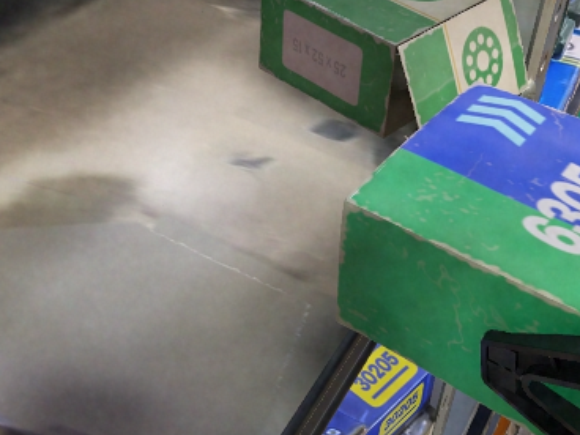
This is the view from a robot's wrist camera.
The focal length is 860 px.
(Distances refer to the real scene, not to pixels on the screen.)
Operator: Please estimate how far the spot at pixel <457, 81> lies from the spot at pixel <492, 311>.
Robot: Roughly 14cm.
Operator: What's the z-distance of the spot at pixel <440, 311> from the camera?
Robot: Roughly 20cm.
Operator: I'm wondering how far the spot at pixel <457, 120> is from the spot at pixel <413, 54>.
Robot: Roughly 8cm.
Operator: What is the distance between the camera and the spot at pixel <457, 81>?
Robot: Roughly 31cm.
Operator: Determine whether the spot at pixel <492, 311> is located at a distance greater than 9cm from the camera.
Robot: Yes.
